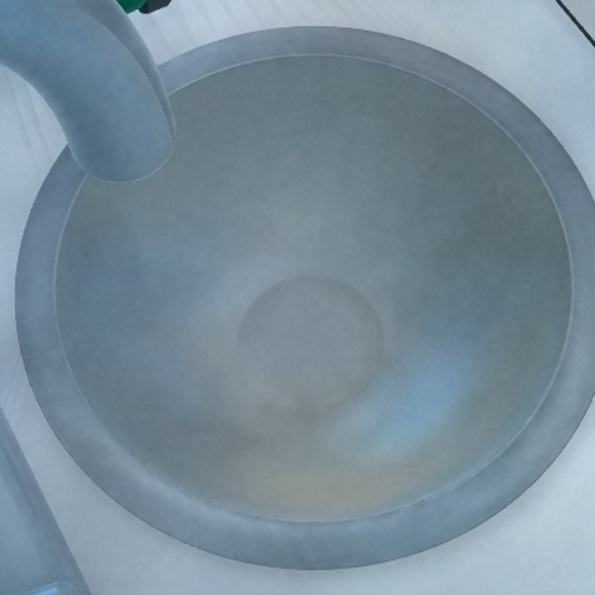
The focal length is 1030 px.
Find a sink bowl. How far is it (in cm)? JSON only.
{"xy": [324, 248], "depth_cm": 34.7}
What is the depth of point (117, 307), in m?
0.314
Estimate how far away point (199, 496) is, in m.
0.264
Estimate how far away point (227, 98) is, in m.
0.318
